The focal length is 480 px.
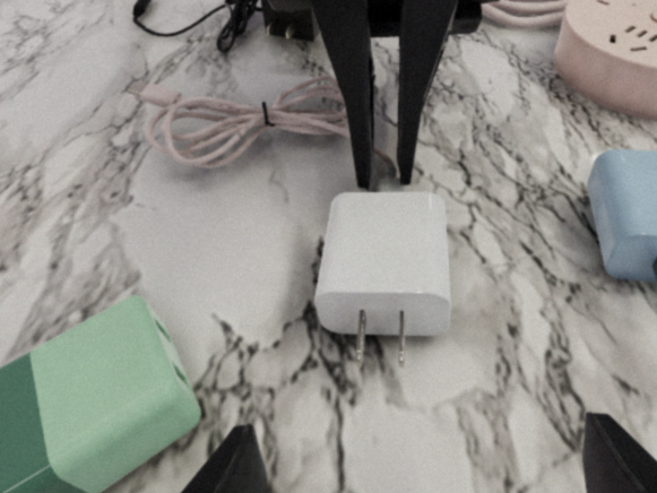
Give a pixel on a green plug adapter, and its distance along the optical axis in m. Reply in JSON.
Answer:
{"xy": [122, 392], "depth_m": 0.147}

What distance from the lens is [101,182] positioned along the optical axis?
243 millimetres

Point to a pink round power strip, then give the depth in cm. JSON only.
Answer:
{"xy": [606, 42], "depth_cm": 20.7}

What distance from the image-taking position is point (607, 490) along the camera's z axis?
0.082m

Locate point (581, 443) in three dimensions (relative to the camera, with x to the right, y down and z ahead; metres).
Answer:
(0.074, 0.054, 0.144)

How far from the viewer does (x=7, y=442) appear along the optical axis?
0.145m

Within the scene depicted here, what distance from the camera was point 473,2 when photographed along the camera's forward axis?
0.190 metres

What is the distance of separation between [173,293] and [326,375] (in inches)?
2.73

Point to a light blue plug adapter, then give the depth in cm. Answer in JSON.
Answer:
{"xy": [641, 201], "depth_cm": 15.4}

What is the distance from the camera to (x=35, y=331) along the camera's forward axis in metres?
0.198

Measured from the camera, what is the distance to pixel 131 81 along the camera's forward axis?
29.5cm

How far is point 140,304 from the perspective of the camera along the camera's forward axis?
16.5 centimetres

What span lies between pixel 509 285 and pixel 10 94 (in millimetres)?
310

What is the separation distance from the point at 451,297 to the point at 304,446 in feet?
0.221

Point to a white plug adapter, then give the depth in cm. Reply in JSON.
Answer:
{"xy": [371, 270], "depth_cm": 15.4}

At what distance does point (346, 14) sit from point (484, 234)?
0.332 ft

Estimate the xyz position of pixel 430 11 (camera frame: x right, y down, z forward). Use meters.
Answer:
(0.037, -0.084, 0.152)

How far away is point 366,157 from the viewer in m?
0.179
